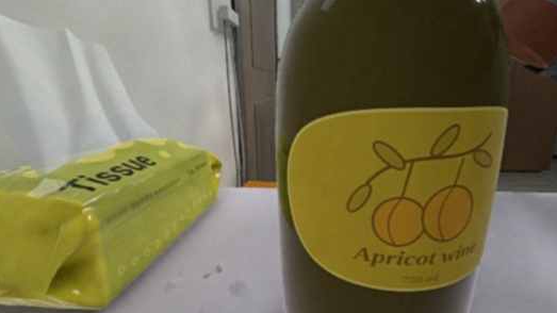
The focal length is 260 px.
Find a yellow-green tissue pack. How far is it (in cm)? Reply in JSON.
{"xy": [89, 217], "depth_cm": 14.1}
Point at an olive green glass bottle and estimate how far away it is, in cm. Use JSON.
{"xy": [390, 14], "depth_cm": 6.4}
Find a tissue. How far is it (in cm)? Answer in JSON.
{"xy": [77, 118], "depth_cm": 18.4}
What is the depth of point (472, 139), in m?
0.068
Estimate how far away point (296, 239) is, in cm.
9.0
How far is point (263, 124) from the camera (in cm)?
128.7
